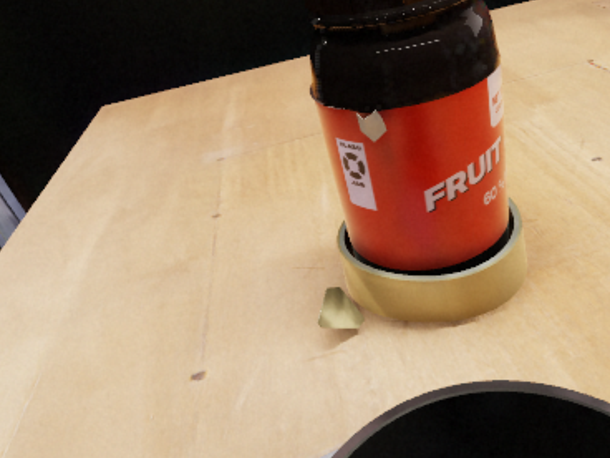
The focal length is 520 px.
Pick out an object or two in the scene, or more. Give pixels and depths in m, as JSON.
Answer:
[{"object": "beige tape roll", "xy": [370, 291], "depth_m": 0.217}, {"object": "jar", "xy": [400, 191], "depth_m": 0.186}]

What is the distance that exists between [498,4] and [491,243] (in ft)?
1.79

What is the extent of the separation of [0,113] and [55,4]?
16.0 cm

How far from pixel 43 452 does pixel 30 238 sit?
7.93 inches

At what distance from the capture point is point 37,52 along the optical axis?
2.085 ft

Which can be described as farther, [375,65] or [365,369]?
[365,369]

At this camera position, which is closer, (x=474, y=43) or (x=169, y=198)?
(x=474, y=43)

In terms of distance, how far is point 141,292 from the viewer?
0.29 metres

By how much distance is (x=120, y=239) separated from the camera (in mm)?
347

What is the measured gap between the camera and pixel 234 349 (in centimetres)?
23.5

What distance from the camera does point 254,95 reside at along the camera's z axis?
1.734 ft

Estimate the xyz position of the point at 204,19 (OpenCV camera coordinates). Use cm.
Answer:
(-10.8, -23.1, 60.0)

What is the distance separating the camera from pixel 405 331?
0.708 feet

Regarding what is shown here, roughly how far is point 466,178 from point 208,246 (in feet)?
0.57

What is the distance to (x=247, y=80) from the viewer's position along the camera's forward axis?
0.58 metres

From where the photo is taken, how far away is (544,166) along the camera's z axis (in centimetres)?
29.2

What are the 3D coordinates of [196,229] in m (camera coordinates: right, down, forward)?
(-0.065, 0.001, 0.333)

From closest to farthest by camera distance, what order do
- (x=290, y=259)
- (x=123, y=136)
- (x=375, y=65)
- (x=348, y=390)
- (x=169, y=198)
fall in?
(x=375, y=65) < (x=348, y=390) < (x=290, y=259) < (x=169, y=198) < (x=123, y=136)
